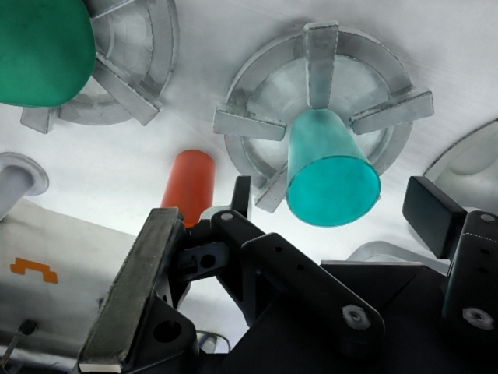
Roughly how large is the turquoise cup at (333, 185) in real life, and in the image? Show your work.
Actual size ~ 7.3 cm
Edges: (333, 112), (333, 227)
Size in the image = 227 - 112 = 115 px
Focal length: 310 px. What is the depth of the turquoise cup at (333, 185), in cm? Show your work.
Distance from the camera = focal length * actual size / size in the image = 310 * 7.3 / 115 = 19.7 cm
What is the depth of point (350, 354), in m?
0.06
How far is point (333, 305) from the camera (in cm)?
7.0
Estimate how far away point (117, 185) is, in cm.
27.0
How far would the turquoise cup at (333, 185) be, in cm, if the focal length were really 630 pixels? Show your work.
Distance from the camera = focal length * actual size / size in the image = 630 * 7.3 / 115 = 40.0 cm
